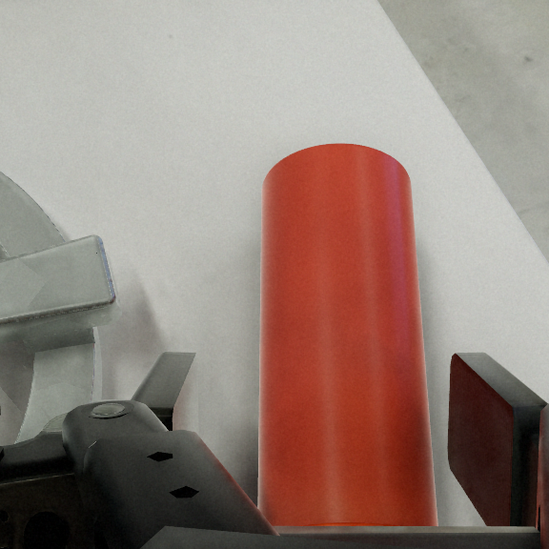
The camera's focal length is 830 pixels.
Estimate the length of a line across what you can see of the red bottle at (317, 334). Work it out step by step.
True size ≈ 3.3 cm
Edge pixels: (260, 334), (422, 334)
Apparent size = 422 − 260 = 162 px
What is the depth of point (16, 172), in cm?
21.1
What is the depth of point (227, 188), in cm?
21.4
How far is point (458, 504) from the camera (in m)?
0.179
